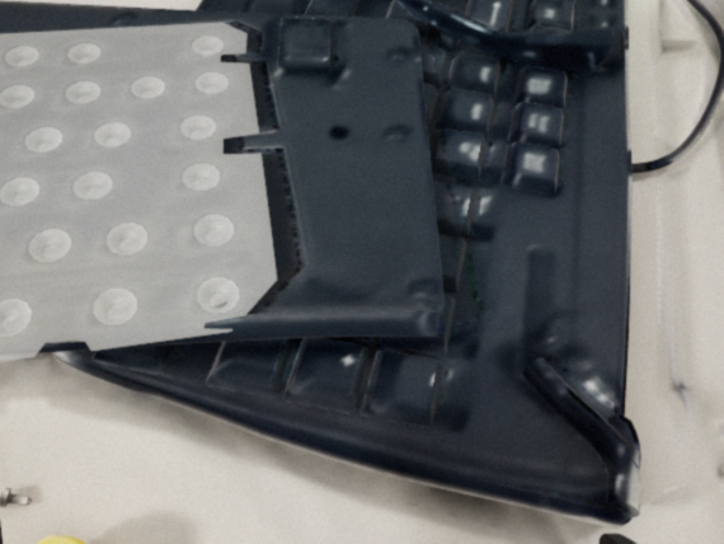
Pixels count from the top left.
Prompt: Which horizontal and vertical shift centers the end effector on the translucent keyboard membrane?
A. left: 0.06 m, then down: 0.02 m B. left: 0.06 m, then up: 0.02 m C. right: 0.06 m, then up: 0.02 m D. right: 0.06 m, then down: 0.02 m
Response: B. left: 0.06 m, then up: 0.02 m

Prompt: Is the target, the point at [654, 453], left or right of where the fingers are?
A. left B. right
Response: B. right

Prompt: I need the distance from the fingertips to the point at [33, 446].
A. 0.21 m B. 0.14 m C. 0.09 m D. 0.32 m
Response: C. 0.09 m

Prompt: The translucent keyboard membrane: still ahead of the fingertips after they advance 0.13 m in the direction they face?
A. No B. Yes
Response: A. No

Prompt: Is the point at [654, 453] beyond where the jaws end up after a 0.044 m advance along their pointing direction?
A. Yes B. No
Response: A. Yes

